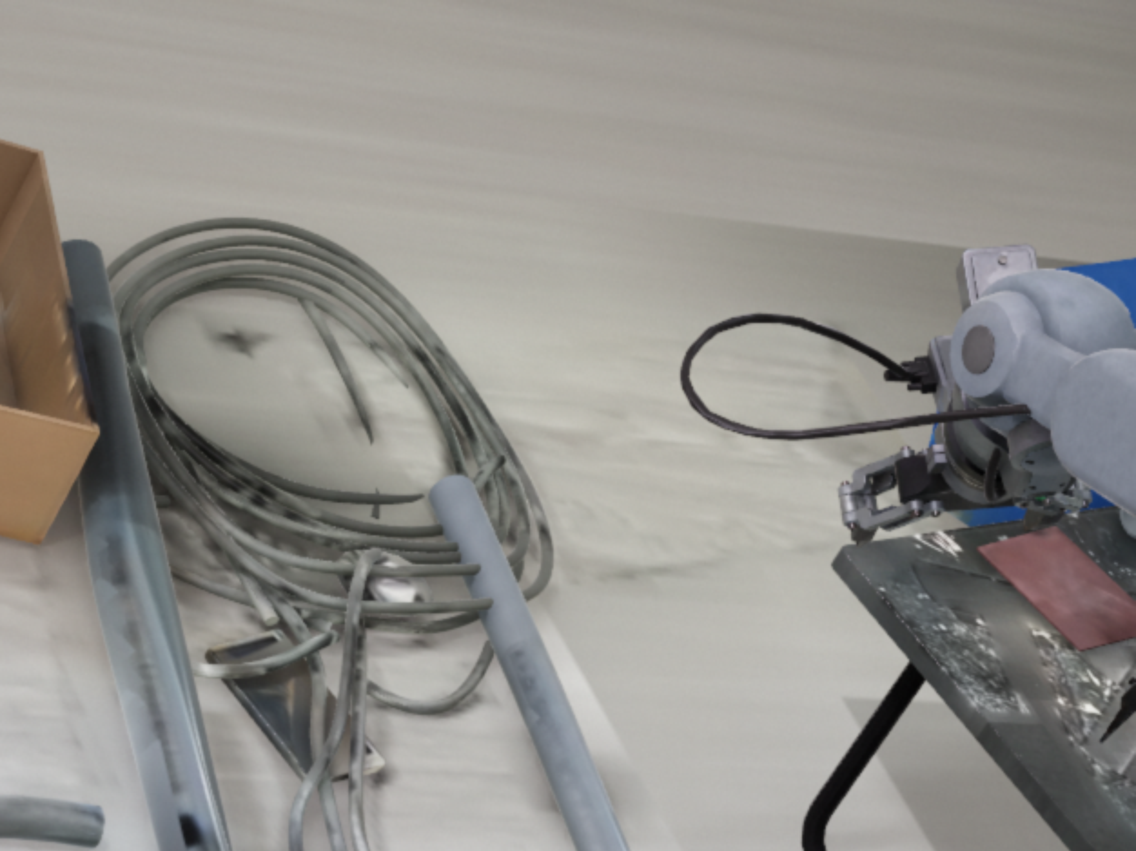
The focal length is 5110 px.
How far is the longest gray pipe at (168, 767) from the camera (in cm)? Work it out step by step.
Actual size ≈ 4.7 cm
Opposite edges: (138, 774), (212, 758)
Apparent size = √((212 − 138)² + (774 − 758)²) = 76 px
Distance = focal length × actual size ÷ apparent size = 5110 × 4.7 ÷ 76 = 316.0 cm
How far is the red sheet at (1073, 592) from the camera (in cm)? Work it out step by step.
Actual size ≈ 9.9 cm
Opposite edges: (1018, 537), (1121, 640)
Apparent size = √((1121 − 1018)² + (640 − 537)²) = 146 px
Distance = focal length × actual size ÷ apparent size = 5110 × 9.9 ÷ 146 = 346.5 cm
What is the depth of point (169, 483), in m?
3.37
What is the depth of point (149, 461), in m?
3.38
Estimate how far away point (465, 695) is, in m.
3.37
